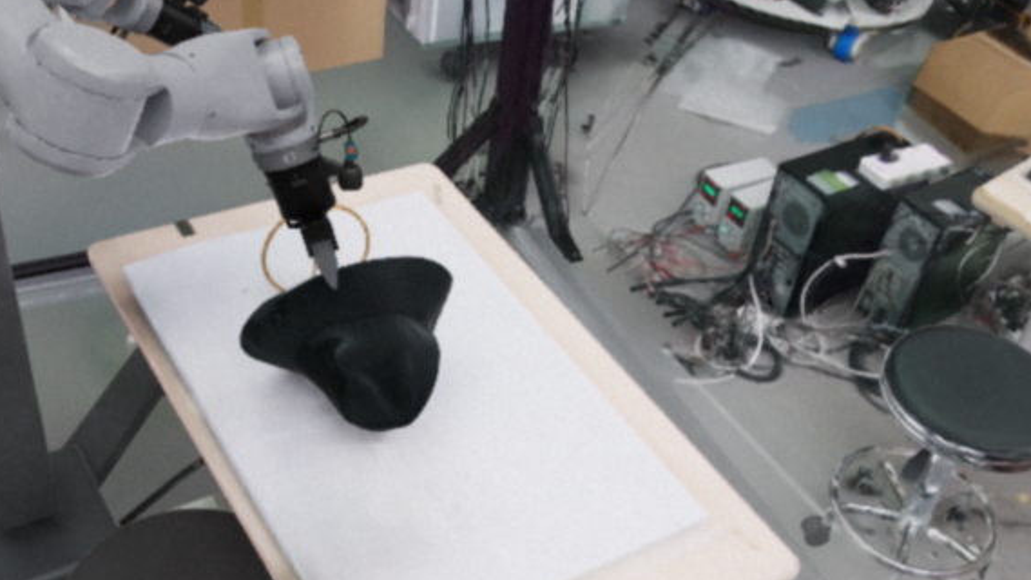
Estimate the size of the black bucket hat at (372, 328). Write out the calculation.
Actual size ≈ 21.2 cm
Edge pixels: (302, 281), (438, 372)
Size in pixels = sqrt((438 - 302)^2 + (372 - 281)^2) = 164 px
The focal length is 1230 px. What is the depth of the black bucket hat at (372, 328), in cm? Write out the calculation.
Distance = focal length * actual size / size in pixels = 1230 * 21.2 / 164 = 159.0 cm
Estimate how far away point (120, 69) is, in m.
1.06
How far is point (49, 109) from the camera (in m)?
1.06
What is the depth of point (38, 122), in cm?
106.2
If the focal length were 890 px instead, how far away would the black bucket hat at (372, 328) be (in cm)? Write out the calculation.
Distance = focal length * actual size / size in pixels = 890 * 21.2 / 164 = 115.0 cm
